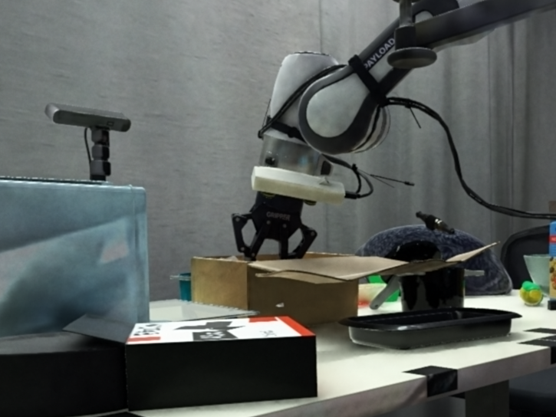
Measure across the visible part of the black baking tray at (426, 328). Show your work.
Actual size ≈ 22.4 cm
Opposite edges: (349, 336), (511, 320)
Apparent size = √((511 − 349)² + (336 − 320)²) = 163 px
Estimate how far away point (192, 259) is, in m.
1.15
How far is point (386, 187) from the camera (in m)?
2.37
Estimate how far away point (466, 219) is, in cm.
262.2
